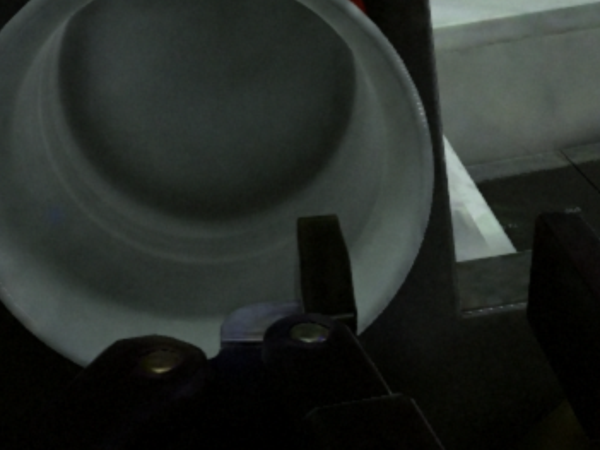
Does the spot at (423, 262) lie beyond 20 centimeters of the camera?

yes

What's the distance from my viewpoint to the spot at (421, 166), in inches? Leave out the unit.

7.6

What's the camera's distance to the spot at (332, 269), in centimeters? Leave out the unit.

14.7

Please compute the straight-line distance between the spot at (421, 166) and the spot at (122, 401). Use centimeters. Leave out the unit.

9.7

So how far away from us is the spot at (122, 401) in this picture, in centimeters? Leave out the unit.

11.1

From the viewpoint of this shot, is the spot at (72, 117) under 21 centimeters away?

no

